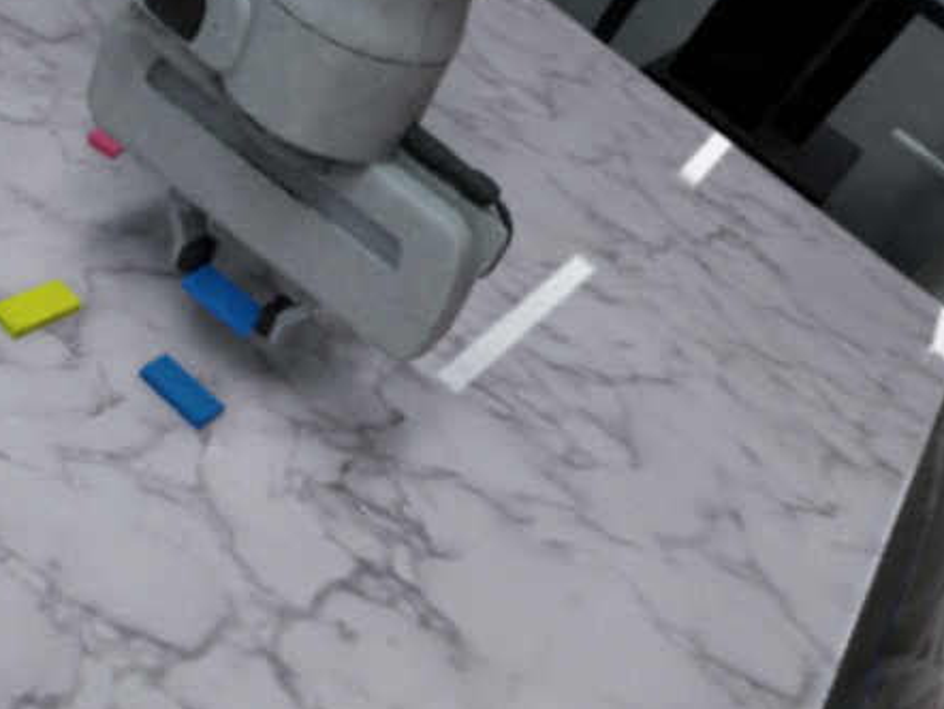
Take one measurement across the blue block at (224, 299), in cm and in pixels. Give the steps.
Real size: about 4.0 cm
Edge pixels: (192, 273), (253, 322)
Size in the image = sqrt((253 - 192)^2 + (322 - 273)^2) = 78 px
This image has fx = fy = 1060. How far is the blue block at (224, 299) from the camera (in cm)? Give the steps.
Distance from the camera = focal length * real size / size in the image = 1060 * 4.0 / 78 = 54.4 cm
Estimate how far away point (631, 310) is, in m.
0.77
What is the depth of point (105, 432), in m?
0.51
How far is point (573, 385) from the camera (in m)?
0.68
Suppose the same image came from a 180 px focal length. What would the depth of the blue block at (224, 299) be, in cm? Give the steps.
Distance from the camera = focal length * real size / size in the image = 180 * 4.0 / 78 = 9.2 cm
